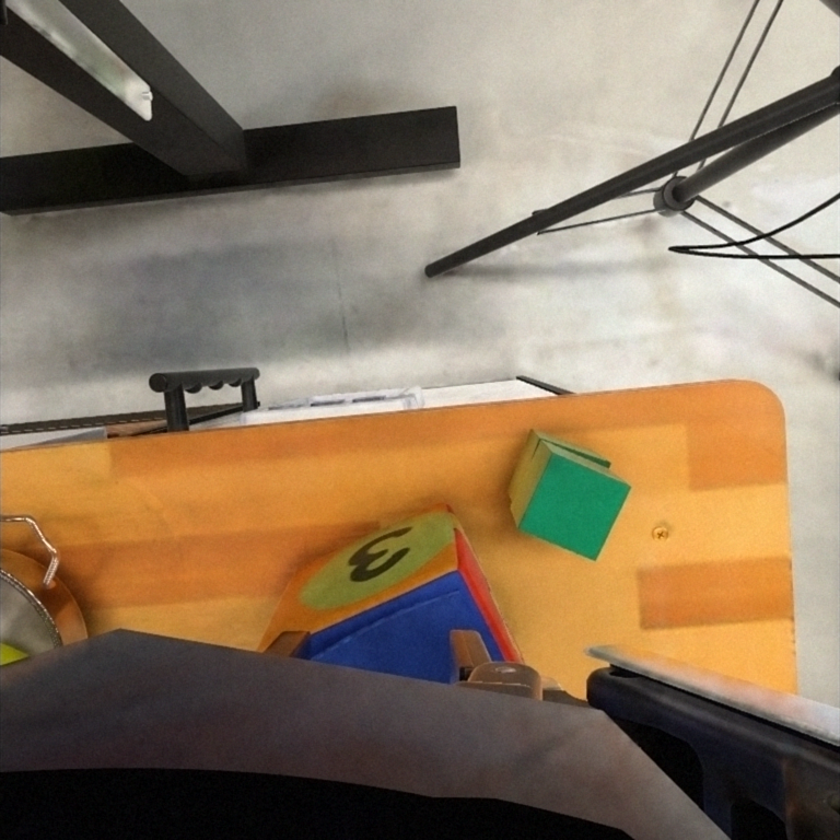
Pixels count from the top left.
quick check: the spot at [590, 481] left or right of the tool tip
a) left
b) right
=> b)
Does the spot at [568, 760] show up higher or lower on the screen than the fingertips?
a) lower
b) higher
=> a)
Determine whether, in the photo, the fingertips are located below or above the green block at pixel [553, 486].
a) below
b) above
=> a)
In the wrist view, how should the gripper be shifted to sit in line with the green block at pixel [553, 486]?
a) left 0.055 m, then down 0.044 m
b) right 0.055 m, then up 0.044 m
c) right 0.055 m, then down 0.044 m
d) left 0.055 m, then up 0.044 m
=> b)
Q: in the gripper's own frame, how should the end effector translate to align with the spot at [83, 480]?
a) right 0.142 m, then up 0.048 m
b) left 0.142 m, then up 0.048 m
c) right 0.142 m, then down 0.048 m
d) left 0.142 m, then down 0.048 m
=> b)
